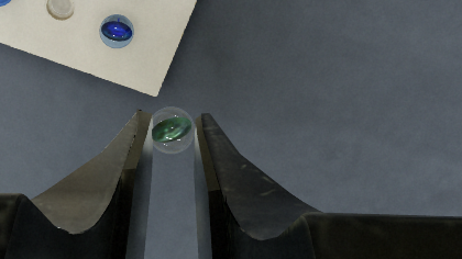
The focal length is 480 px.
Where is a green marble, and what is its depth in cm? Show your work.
Pixel: (166, 136)
Edges: (173, 106), (173, 153)
Apparent size = 153 - 106 = 47 px
Physical size ≈ 1.4 cm
Distance from the camera = focal length · physical size / apparent size = 480 · 1.4 / 47 = 14.3 cm
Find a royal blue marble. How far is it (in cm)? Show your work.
Pixel: (123, 30)
Edges: (99, 31), (133, 31)
Apparent size = 133 - 99 = 34 px
Physical size ≈ 1.3 cm
Distance from the camera = focal length · physical size / apparent size = 480 · 1.3 / 34 = 18.4 cm
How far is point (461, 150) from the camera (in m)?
0.22
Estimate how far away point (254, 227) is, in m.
0.07
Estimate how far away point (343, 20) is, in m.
0.20
